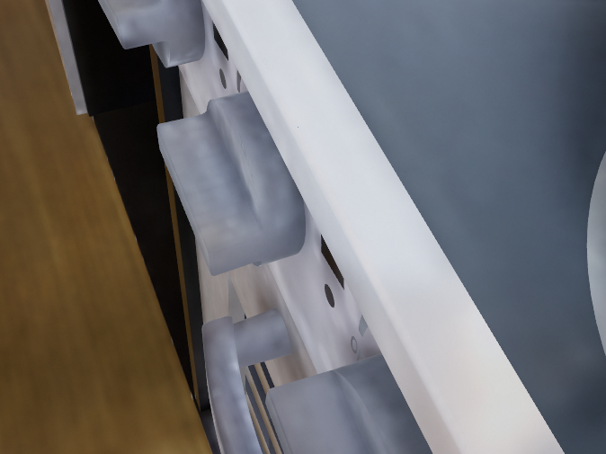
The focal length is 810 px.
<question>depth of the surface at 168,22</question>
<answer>The scene depth at the surface at 168,22 is 8.1 in.</answer>
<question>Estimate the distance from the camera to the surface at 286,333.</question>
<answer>The camera is separated from the surface at 286,333 by 9.5 in.</answer>
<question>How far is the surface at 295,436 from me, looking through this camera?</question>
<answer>The distance from the camera to the surface at 295,436 is 5.6 in.</answer>
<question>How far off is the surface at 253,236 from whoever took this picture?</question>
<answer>From the lens, the surface at 253,236 is about 6.6 in away.</answer>
